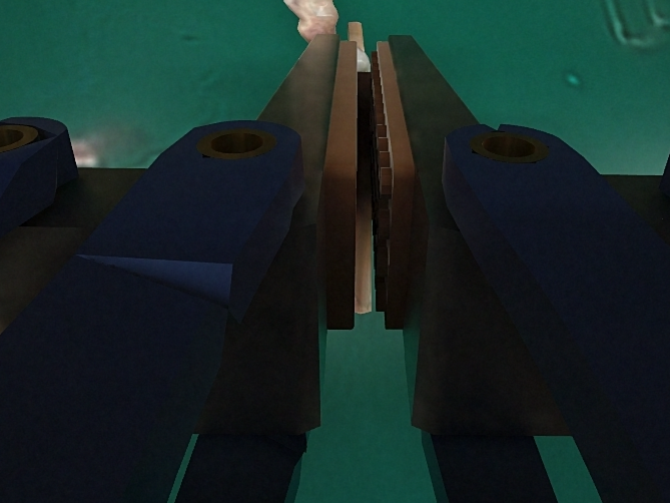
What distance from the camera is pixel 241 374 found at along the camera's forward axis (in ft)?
0.16

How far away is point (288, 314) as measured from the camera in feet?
0.15

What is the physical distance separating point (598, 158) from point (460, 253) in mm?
106

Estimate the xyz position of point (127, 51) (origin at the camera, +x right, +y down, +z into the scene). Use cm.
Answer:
(-5.1, -5.0, 13.5)

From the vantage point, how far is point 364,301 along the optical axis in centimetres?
9.3

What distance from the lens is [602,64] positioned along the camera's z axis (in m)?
0.13

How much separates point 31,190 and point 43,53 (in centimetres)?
11.7

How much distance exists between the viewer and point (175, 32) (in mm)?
136

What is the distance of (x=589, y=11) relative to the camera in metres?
0.13

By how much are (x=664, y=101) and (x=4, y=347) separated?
14.8cm

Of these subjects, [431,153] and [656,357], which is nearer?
[656,357]

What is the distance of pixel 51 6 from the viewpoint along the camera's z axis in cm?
13.7

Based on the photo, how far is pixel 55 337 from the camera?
0.080ft

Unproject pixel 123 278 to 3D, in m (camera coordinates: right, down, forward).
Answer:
(-0.010, 0.001, 0.028)

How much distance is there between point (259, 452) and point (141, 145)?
0.10 metres

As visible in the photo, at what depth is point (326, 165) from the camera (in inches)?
2.02

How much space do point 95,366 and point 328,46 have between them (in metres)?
0.07

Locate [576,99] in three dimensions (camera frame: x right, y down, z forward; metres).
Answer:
(0.060, -0.037, 0.131)

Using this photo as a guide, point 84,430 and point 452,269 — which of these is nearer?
point 84,430
